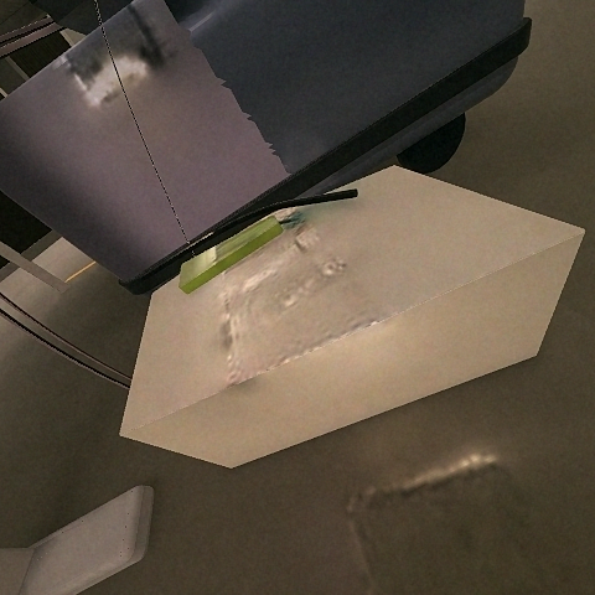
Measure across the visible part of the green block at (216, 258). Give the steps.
Actual size ≈ 14.0 cm
Opposite edges: (178, 283), (277, 220)
Size in pixels = √((277 − 178)² + (283 − 220)²) = 117 px
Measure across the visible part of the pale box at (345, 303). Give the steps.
Actual size ≈ 35.2 cm
Opposite edges: (131, 383), (566, 223)
Size in pixels = √((566 − 131)² + (383 − 223)²) = 463 px
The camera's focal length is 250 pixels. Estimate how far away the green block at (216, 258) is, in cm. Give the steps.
Depth = focal length × actual size / size in pixels = 250 × 14.0 / 117 = 29.9 cm
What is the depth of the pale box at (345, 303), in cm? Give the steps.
Depth = focal length × actual size / size in pixels = 250 × 35.2 / 463 = 19.0 cm
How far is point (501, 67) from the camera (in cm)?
36.4
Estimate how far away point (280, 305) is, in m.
0.217
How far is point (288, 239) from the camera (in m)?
0.282
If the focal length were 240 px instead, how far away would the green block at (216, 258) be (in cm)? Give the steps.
Depth = focal length × actual size / size in pixels = 240 × 14.0 / 117 = 28.7 cm
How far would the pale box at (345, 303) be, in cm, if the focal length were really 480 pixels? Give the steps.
Depth = focal length × actual size / size in pixels = 480 × 35.2 / 463 = 36.5 cm
